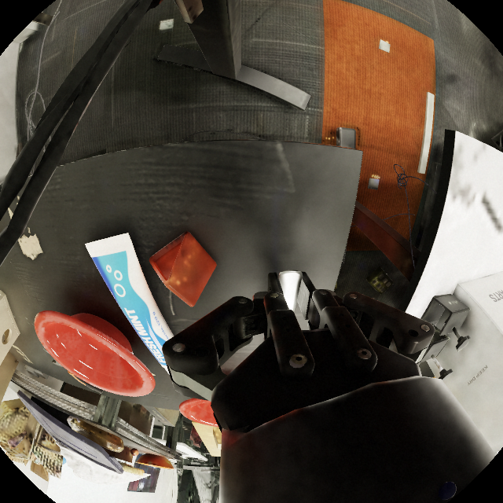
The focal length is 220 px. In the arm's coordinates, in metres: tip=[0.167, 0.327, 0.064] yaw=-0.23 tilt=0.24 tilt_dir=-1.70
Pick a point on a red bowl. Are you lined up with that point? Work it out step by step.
Red bowl: pixel (70, 345)
Spot straight below the gripper: (281, 266)
Offset right in the picture ≈ -0.289 m
Offset up in the picture ≈ -0.125 m
Picture right, in the arm's axes = (cos(yaw), sin(yaw)) = (cos(-0.23), sin(-0.23)) = (0.974, -0.228)
Picture up, in the arm's axes = (-sin(yaw), cos(yaw)) = (0.228, 0.974)
Move = offset right × picture right + offset up × picture up = -0.289 × (0.974, -0.228) + (-0.125) × (0.228, 0.974) = (-0.310, -0.056) m
Goal = tip + move = (0.167, 0.327) + (-0.310, -0.056) = (-0.143, 0.271) m
Length of the move = √((-0.310)² + (-0.056)²) = 0.315 m
Lined up (within 0.02 m)? 0.315 ≥ 0.02, so no
